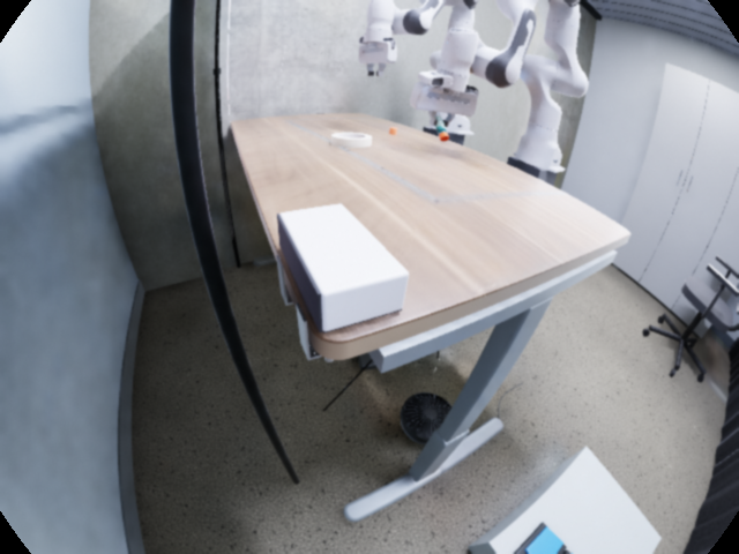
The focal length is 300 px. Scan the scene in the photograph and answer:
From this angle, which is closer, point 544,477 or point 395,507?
point 395,507

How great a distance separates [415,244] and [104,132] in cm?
153.9

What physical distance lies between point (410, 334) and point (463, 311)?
0.062m

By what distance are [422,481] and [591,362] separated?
44.63 inches

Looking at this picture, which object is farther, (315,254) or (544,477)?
(544,477)

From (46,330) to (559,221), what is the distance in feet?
4.221

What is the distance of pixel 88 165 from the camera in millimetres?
829

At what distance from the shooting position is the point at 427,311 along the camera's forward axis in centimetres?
26.1

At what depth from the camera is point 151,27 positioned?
0.743 metres

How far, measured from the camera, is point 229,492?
0.732 metres

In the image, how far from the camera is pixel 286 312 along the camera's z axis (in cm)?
144.7

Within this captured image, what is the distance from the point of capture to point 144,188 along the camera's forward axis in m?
1.168

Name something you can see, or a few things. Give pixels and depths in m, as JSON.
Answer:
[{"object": "tape roll", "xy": [336, 139], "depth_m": 0.748}, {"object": "white box", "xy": [330, 249], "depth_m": 0.248}]

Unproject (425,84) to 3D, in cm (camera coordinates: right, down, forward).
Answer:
(14.4, -49.3, 65.5)

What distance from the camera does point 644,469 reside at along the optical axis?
0.733m

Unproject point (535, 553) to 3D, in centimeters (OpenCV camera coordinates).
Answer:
(43.8, 73.1, 46.6)

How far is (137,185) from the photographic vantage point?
3.733ft

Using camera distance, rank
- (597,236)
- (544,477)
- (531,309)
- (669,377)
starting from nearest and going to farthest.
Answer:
(531,309)
(597,236)
(544,477)
(669,377)
